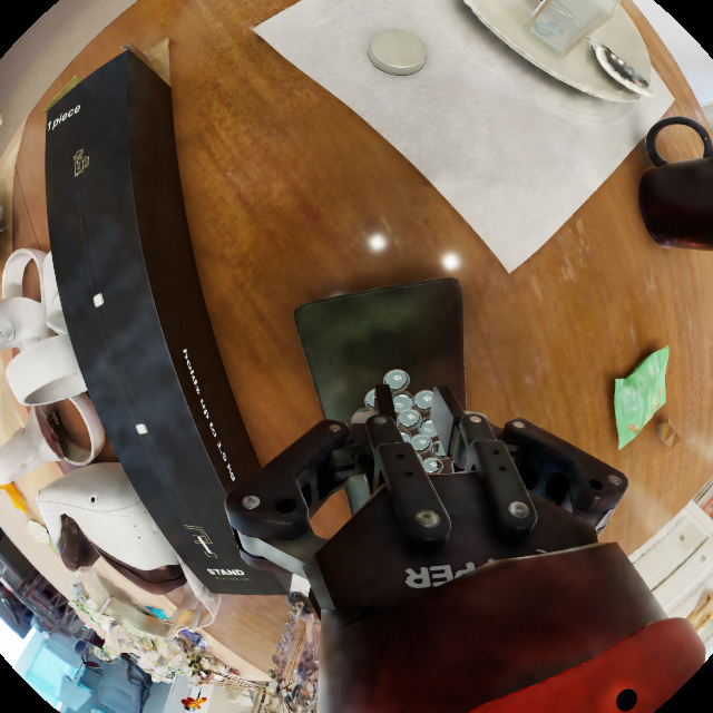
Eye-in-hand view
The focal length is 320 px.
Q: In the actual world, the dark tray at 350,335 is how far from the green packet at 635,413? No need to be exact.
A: 28 cm
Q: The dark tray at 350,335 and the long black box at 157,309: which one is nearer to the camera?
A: the long black box
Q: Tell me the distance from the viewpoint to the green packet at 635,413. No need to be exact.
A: 22 cm
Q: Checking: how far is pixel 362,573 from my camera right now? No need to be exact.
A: 6 cm
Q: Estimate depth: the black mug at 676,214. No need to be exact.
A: 15 cm
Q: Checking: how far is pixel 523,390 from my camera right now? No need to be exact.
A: 24 cm
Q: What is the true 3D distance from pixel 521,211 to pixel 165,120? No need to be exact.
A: 27 cm
